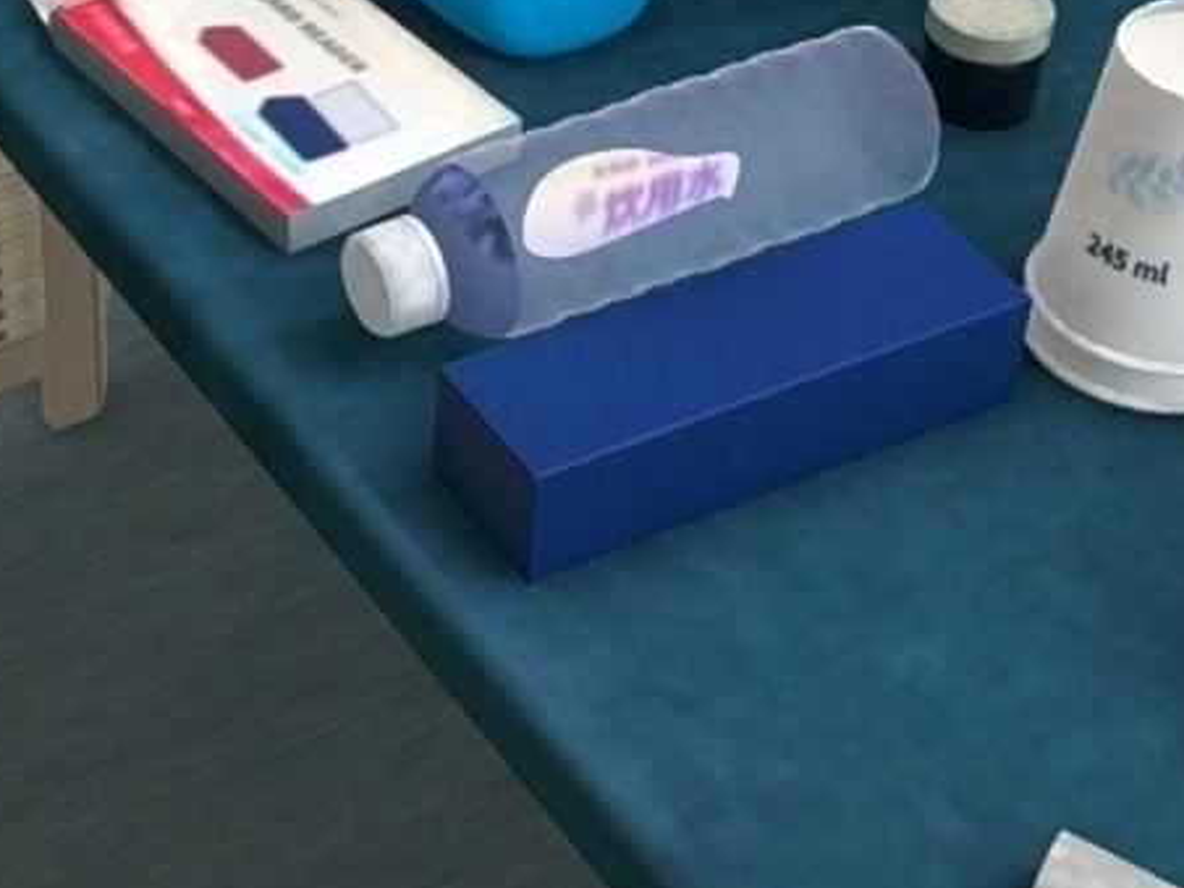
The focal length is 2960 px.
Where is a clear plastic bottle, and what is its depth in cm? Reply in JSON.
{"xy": [684, 213], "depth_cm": 84.4}
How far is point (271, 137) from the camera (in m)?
0.906
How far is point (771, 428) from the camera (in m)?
0.793
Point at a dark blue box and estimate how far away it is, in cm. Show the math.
Location: (527, 425)
Endpoints: (444, 489), (1021, 288)
Apparent span = √((1021 - 444)² + (489 - 288)²) = 611 px
Actual span ≈ 17.1 cm
Depth = focal length · actual span / apparent span = 2960 · 17.1 / 611 = 82.8 cm
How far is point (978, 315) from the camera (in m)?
0.812
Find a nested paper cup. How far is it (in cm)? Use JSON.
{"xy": [1148, 286], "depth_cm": 82.3}
